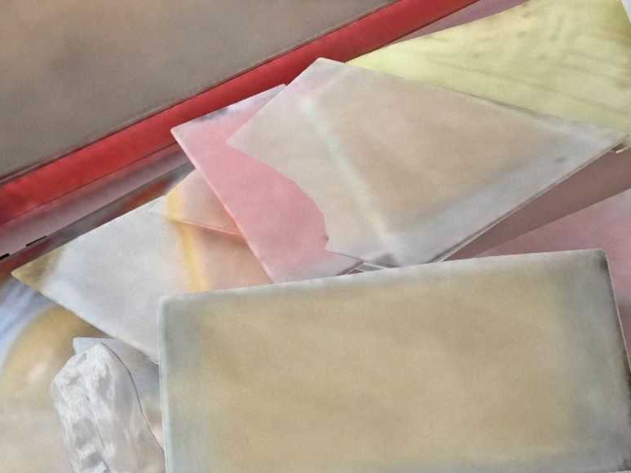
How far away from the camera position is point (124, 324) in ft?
3.02

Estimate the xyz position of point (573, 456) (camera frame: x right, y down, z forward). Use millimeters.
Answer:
(93, 80, 841)

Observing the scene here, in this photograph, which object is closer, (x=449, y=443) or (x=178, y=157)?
(x=449, y=443)

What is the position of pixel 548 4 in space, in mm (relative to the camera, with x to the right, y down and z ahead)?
(97, -97, 969)

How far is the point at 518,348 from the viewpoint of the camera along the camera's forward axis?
86.0 cm

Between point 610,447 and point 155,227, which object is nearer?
point 610,447

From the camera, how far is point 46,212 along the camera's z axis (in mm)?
962

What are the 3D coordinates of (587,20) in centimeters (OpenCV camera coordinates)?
(11.3, -9.0, 96.1)

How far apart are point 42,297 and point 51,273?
3.2cm

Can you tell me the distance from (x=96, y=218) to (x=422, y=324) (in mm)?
171

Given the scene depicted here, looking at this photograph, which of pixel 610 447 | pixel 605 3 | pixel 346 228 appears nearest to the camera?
pixel 610 447

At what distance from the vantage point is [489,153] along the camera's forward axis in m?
0.92

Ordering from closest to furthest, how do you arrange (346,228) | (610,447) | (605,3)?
(610,447) < (346,228) < (605,3)

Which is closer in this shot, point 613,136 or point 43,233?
point 613,136

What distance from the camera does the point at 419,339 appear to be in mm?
863

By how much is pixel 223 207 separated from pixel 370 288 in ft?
0.26

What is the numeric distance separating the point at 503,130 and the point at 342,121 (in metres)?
0.06

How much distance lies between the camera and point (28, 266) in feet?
3.07

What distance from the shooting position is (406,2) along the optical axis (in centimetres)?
96.8

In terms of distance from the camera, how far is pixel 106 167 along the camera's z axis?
95.4cm

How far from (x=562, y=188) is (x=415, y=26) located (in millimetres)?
91

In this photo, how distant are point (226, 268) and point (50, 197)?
0.275 ft

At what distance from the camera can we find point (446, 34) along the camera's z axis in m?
0.96
